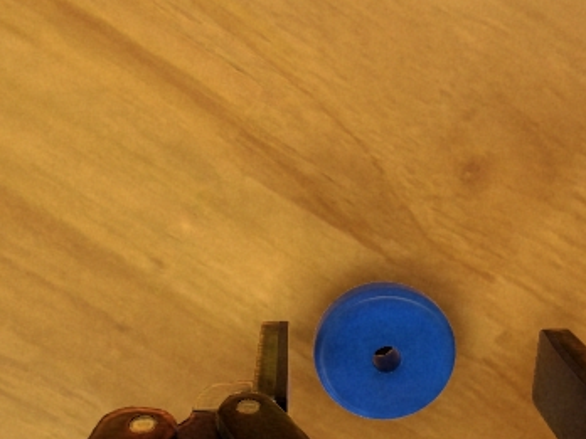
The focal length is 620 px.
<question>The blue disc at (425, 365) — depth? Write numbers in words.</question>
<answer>One hundred sixty-six millimetres</answer>
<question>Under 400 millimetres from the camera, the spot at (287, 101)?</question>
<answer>Yes</answer>
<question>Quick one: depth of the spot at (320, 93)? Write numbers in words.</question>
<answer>One hundred fifty-seven millimetres</answer>
